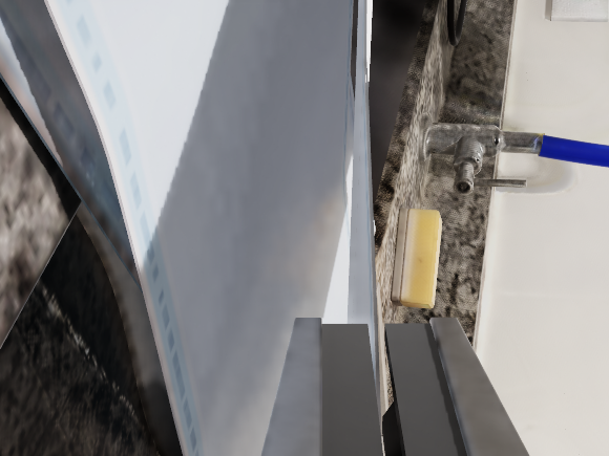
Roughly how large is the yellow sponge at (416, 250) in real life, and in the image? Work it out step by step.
Physical span ≈ 8.2 cm
Edge pixels: (411, 306), (421, 208)
Span in pixels = √((421 - 411)² + (306 - 208)²) = 99 px
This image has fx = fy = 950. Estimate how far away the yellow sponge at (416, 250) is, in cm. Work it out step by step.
Depth = focal length · physical span / span in pixels = 950 · 8.2 / 99 = 78.7 cm
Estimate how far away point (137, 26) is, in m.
0.175
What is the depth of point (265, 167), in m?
0.286
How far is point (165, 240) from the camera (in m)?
0.203
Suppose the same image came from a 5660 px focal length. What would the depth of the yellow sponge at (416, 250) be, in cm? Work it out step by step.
Depth = focal length · physical span / span in pixels = 5660 · 8.2 / 99 = 468.8 cm
